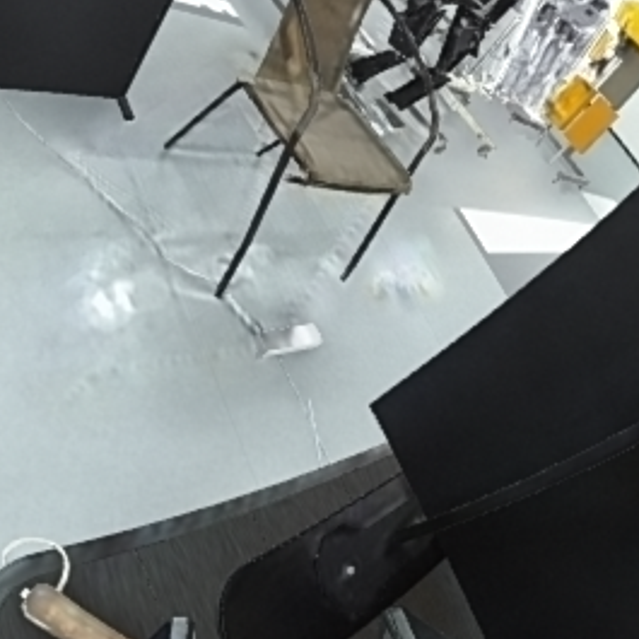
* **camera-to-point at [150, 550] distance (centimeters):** 28.5
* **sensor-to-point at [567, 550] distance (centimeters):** 33.4
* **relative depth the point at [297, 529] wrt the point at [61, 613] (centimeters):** 13.2
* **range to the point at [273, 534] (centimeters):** 33.8
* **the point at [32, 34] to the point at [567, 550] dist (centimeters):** 155.0
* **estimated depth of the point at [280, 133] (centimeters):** 119.7
